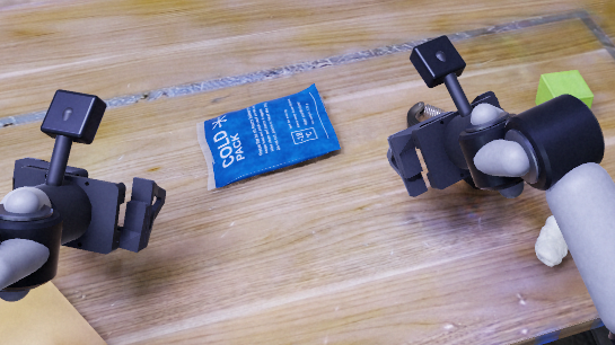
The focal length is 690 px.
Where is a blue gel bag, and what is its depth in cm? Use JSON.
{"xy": [248, 135], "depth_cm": 87.3}
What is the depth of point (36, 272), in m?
0.517
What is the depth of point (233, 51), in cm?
102.0
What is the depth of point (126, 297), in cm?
72.3
